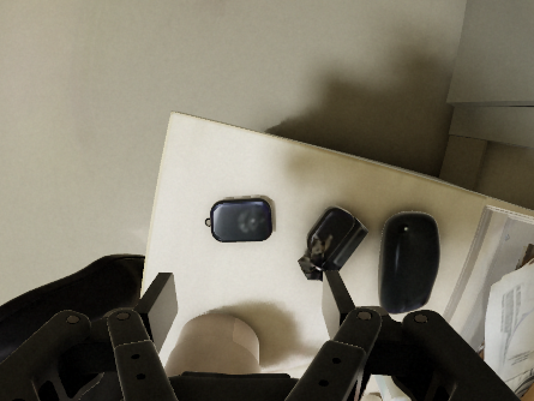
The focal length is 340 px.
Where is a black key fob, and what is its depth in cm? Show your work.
Position in the image: (222, 217)
Edge pixels: (206, 219), (272, 219)
Apparent span = 272 - 206 = 66 px
Physical span ~ 6.0 cm
Depth = focal length * physical span / apparent span = 340 * 6.0 / 66 = 30.9 cm
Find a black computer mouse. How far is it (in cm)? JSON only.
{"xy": [414, 237], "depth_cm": 28.1}
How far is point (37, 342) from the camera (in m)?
0.08
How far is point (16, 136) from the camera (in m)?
1.06
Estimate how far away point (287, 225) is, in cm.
31.0
